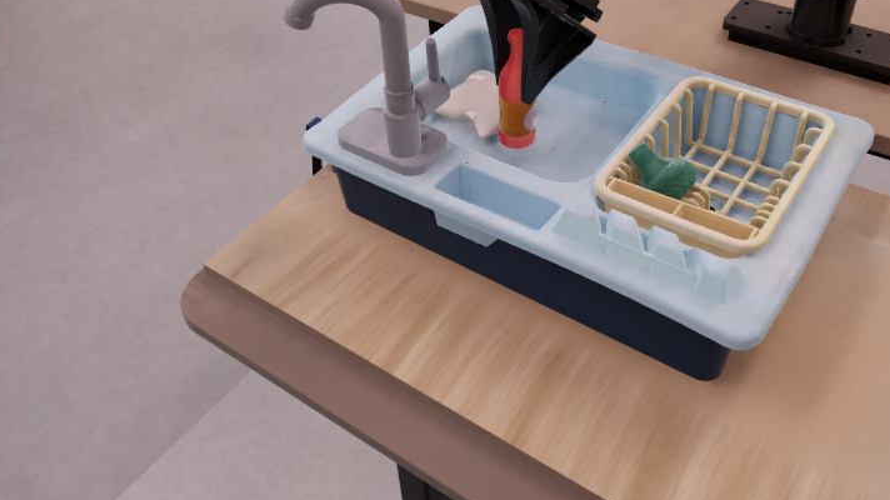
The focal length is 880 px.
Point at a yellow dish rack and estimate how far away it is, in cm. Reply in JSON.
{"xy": [683, 213], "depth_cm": 65.1}
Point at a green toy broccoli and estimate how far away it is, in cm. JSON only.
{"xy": [661, 178], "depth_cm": 66.1}
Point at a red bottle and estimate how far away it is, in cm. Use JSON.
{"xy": [520, 129], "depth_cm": 75.5}
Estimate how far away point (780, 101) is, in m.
0.73
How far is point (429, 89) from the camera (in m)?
0.70
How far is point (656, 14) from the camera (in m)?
1.09
